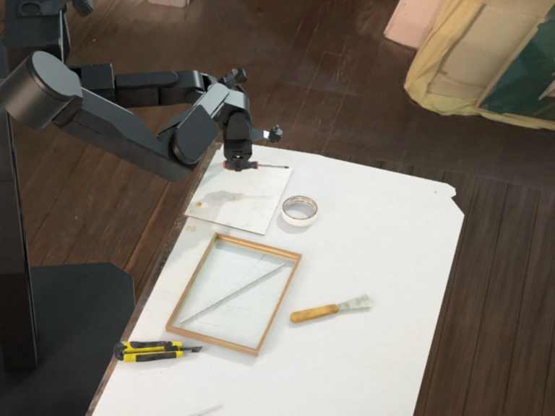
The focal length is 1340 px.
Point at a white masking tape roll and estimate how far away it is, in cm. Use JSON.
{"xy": [303, 222], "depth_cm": 317.2}
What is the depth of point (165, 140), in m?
2.847
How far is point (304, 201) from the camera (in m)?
3.231
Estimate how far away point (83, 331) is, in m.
3.515
